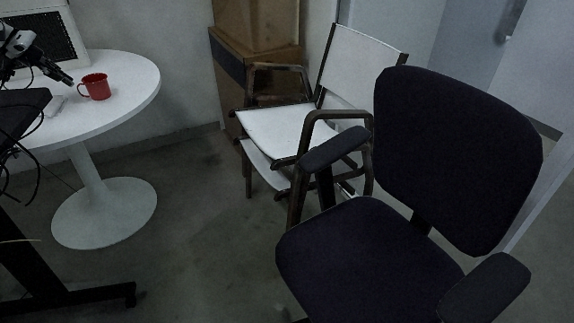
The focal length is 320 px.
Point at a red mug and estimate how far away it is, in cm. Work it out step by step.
Pixel: (93, 86)
Edge pixels: (90, 74), (96, 100)
Size in pixels = sqrt((96 - 90)^2 + (100 - 74)^2) = 27 px
Real size ≈ 10.9 cm
Depth = focal length * real size / size in pixels = 320 * 10.9 / 27 = 129.2 cm
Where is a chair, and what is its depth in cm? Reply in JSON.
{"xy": [300, 125], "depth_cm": 151.8}
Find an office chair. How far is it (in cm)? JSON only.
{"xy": [430, 170], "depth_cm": 92.5}
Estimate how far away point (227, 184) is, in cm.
197.8
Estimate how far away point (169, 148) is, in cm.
225.5
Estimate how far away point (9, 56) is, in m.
1.040
